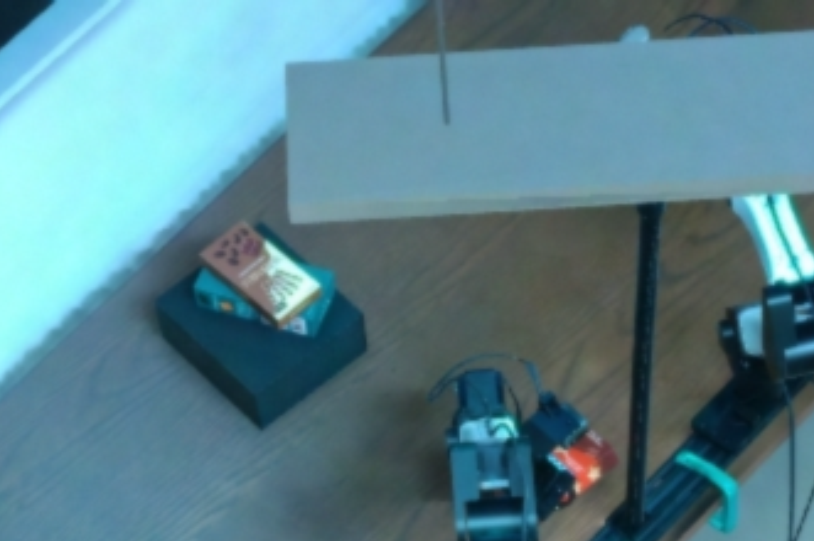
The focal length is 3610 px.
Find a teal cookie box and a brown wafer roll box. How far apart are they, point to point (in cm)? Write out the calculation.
Teal cookie box: at (212, 288), depth ≈ 456.7 cm
Brown wafer roll box: at (286, 293), depth ≈ 452.9 cm
Offset across the image ≈ 9.5 cm
Depth offset = 456.7 − 452.9 = 3.8 cm
Distance = √(offset across the image² + depth offset²) = √(9.5² + 3.8²) = 10.2 cm
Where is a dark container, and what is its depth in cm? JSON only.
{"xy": [225, 343], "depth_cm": 457.2}
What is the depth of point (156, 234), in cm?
487.4
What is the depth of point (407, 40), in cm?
491.0
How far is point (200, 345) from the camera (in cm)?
457.8
